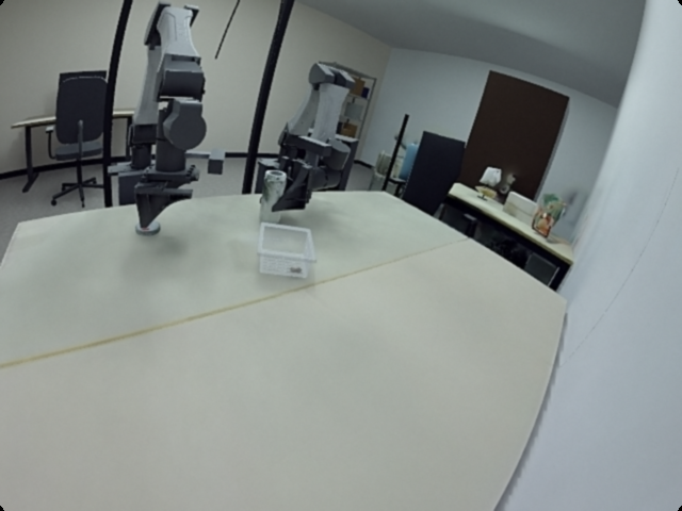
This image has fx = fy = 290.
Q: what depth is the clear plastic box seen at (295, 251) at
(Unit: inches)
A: 21.8 inches
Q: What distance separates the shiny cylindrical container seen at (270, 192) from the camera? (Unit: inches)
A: 23.6 inches
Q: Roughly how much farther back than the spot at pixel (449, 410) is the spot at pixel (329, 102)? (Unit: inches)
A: 14.2 inches
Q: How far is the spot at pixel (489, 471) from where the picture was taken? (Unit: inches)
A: 9.4 inches
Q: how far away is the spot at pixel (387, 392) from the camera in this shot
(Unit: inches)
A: 12.8 inches
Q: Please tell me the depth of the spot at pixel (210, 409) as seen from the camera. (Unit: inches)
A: 9.6 inches
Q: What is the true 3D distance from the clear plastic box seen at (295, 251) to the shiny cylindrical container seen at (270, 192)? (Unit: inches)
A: 5.9 inches
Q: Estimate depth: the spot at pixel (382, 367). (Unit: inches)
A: 14.1 inches
